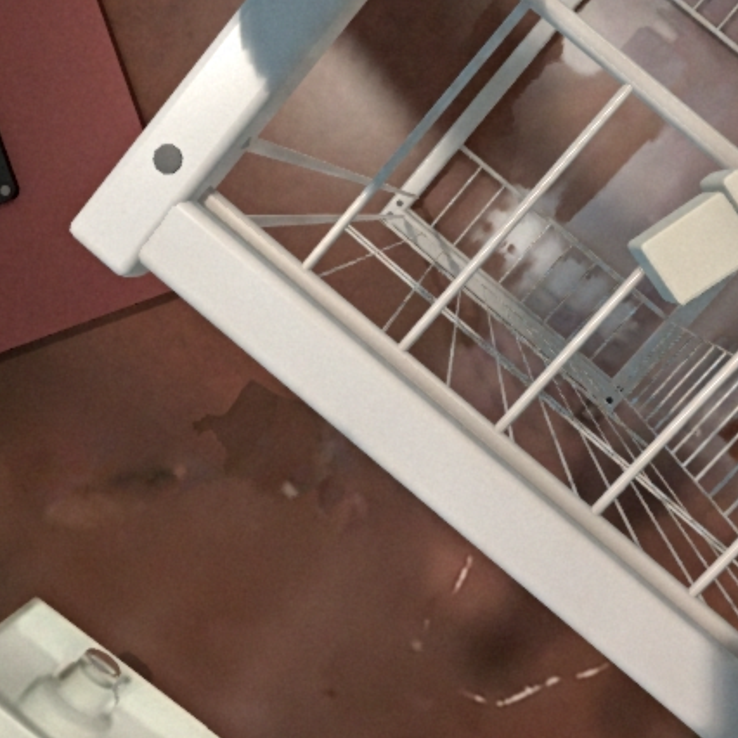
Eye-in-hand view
> Depth estimate for the surface at (712, 695), please. Answer in centimeters.
~24.2 cm
> Give me the depth of the surface at (73, 71). Answer in centimeters.
~105.0 cm
> Estimate the real-world distance between the surface at (310, 349) and the small beige plastic connector at (686, 262). Answer in centimeters.
~7.8 cm
